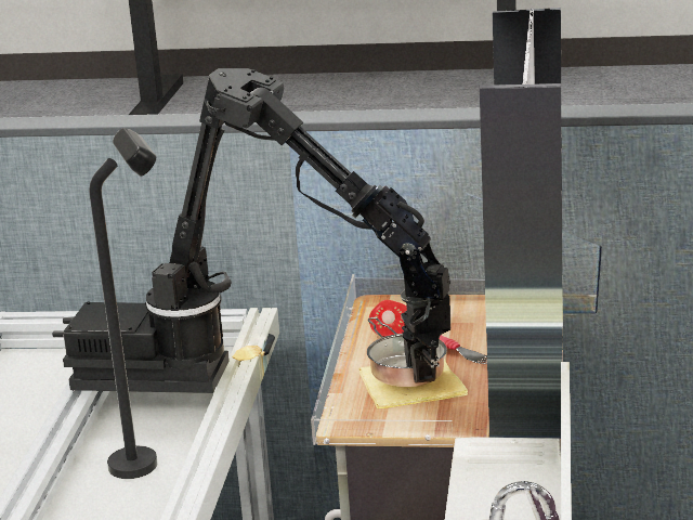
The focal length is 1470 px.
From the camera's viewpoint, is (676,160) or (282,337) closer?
(676,160)

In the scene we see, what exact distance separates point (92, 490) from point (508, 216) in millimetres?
591

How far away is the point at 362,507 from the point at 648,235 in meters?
0.608

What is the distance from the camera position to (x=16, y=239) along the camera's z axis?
2212mm

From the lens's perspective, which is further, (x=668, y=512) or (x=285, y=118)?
(x=668, y=512)

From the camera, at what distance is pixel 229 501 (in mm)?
2347

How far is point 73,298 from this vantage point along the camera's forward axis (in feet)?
7.346

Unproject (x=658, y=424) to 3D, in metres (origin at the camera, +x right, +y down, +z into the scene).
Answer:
(0.465, 0.244, 2.191)

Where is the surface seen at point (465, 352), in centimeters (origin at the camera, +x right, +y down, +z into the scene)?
(15.3, 12.0, 190.2)

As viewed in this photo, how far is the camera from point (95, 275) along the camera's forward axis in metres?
2.218

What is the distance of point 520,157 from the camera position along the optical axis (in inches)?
61.71

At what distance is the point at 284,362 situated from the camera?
87.96 inches

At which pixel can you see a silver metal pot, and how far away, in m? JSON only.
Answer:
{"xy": [393, 368], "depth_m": 1.787}

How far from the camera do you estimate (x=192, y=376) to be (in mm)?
1859

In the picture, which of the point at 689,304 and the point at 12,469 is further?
the point at 689,304

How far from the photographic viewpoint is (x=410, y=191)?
2.097 metres

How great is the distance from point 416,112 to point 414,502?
598 millimetres

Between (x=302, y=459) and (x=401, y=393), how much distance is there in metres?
0.530
